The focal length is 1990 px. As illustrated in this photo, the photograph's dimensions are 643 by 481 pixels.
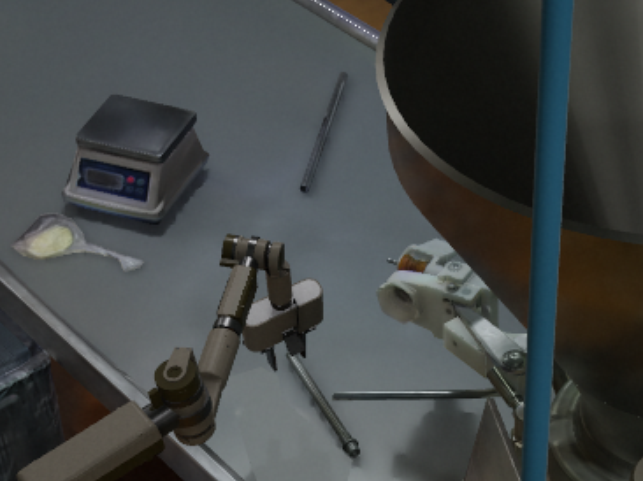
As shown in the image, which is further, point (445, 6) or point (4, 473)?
point (4, 473)

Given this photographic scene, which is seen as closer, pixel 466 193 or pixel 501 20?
pixel 466 193

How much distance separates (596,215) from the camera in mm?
2797

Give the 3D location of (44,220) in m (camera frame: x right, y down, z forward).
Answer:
(-0.567, -0.041, 4.070)

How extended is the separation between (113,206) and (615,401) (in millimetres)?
1722

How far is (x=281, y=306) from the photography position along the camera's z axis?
3.406m

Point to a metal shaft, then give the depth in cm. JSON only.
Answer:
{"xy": [348, 445], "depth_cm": 353.0}

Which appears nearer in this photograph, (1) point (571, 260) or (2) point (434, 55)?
(1) point (571, 260)

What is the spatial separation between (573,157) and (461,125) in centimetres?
20.2

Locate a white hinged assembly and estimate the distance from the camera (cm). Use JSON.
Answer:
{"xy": [459, 348], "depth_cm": 336.3}

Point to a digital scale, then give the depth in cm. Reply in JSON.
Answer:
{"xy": [129, 141], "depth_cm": 406.7}

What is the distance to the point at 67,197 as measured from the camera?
4.116 m

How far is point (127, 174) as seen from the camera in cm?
406.9

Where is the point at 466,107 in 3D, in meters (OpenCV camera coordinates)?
(0.196, -0.179, 2.697)

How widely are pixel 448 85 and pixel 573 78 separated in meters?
0.213

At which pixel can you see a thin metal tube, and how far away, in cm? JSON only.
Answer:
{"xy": [341, 79], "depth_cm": 444.0}

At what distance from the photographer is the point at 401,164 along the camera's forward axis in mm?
2415

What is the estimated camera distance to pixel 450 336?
3370 millimetres

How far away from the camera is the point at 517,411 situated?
2.826 m

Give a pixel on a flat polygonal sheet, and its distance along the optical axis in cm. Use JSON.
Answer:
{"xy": [292, 445], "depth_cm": 356.7}

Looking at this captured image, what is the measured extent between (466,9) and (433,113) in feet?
0.569

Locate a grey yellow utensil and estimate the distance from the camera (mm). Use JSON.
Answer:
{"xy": [34, 243], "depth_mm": 4022}

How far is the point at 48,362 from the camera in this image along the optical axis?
3.916m
